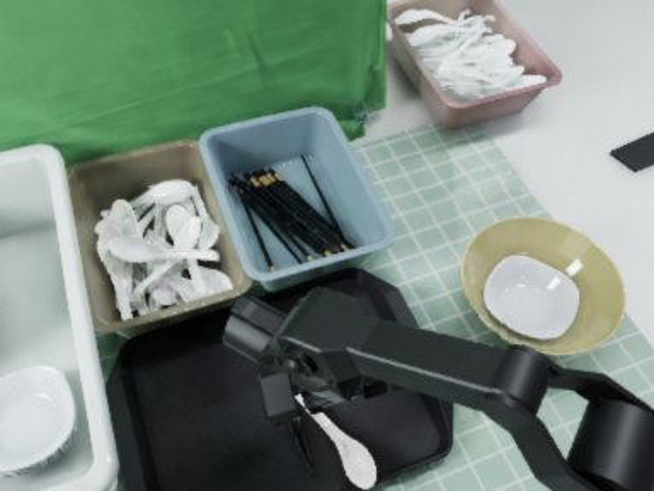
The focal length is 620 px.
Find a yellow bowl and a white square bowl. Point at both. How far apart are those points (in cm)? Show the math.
Yellow bowl: pixel (566, 258), depth ≈ 91.1 cm
White square bowl: pixel (544, 299), depth ≈ 90.6 cm
Gap in the image plane ≈ 6.9 cm
Depth gap = 91.1 - 90.6 = 0.5 cm
Total distance = √(gap in the image plane² + depth gap²) = √(6.9² + 0.5²) = 6.9 cm
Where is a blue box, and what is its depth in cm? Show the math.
Location: (244, 150)
Edge pixels: (225, 220), (364, 168)
Size in pixels = √((364 - 225)² + (220 - 168)²) = 148 px
Physical size ≈ 23.0 cm
Depth = focal length · physical size / size in pixels = 620 · 23.0 / 148 = 96.4 cm
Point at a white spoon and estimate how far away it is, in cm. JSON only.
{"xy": [361, 474], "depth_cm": 76.6}
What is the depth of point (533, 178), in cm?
106.3
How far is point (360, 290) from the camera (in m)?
0.930
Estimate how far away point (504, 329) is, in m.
0.868
